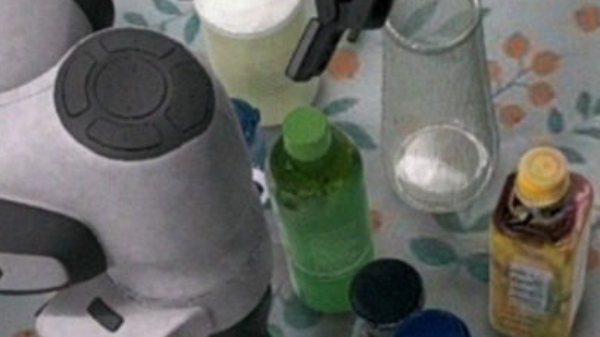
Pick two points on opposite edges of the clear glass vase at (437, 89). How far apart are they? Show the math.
Real size ≈ 7.4 cm
Endpoints: (381, 89), (490, 89)
Size in the image = 490 − 381 = 109 px
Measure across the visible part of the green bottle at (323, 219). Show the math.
Real size ≈ 6.0 cm
Endpoints: (279, 229), (368, 210)
Size in the image = √((368 − 279)² + (229 − 210)²) = 91 px
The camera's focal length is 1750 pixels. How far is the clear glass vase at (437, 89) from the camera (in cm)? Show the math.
Depth = focal length × real size ÷ size in the image = 1750 × 7.4 ÷ 109 = 118.8 cm
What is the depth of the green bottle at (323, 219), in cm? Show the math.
Depth = focal length × real size ÷ size in the image = 1750 × 6.0 ÷ 91 = 115.4 cm
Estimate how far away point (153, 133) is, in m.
0.771
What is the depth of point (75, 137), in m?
0.772
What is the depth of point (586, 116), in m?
1.291
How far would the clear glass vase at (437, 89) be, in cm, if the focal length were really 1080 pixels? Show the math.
Depth = focal length × real size ÷ size in the image = 1080 × 7.4 ÷ 109 = 73.3 cm
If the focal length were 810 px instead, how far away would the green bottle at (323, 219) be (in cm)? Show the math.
Depth = focal length × real size ÷ size in the image = 810 × 6.0 ÷ 91 = 53.4 cm
